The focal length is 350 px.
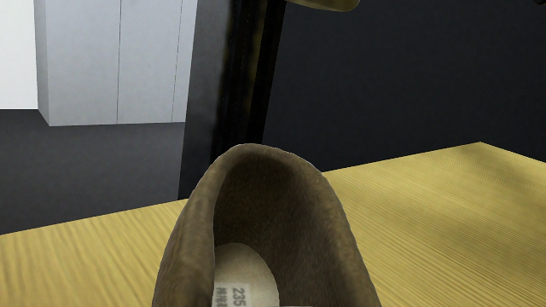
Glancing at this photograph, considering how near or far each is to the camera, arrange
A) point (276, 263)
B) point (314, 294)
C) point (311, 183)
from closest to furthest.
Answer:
point (314, 294)
point (311, 183)
point (276, 263)

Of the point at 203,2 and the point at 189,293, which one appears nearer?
the point at 189,293

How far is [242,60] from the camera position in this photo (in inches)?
21.65

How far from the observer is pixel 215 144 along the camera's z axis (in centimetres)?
57.5

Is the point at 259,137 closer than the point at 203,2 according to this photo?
No

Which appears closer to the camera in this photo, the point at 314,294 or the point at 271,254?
the point at 314,294

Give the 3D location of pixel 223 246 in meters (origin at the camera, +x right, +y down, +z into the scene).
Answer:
(-0.030, 0.055, 0.210)

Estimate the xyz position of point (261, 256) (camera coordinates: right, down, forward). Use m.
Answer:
(-0.007, 0.060, 0.207)

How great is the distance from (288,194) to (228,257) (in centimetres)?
5.3

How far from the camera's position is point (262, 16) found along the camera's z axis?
1.728ft

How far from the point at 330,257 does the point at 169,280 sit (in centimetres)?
5.8

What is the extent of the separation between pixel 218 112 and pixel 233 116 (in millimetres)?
23

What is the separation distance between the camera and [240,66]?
0.53 metres

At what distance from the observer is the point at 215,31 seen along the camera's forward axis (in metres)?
0.54

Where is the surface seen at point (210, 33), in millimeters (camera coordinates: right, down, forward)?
(-97, -186, 547)

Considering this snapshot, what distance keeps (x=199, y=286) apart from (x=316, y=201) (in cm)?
6.6

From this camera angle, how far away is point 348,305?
0.376 feet

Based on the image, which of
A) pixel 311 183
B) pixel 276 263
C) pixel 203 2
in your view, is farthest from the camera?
pixel 203 2

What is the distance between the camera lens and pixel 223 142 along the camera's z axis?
0.56m

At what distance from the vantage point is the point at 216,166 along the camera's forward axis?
0.558 ft

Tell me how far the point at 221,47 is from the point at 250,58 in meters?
0.05

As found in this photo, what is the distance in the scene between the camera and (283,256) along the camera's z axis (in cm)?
18.9

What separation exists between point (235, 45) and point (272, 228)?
0.37 meters
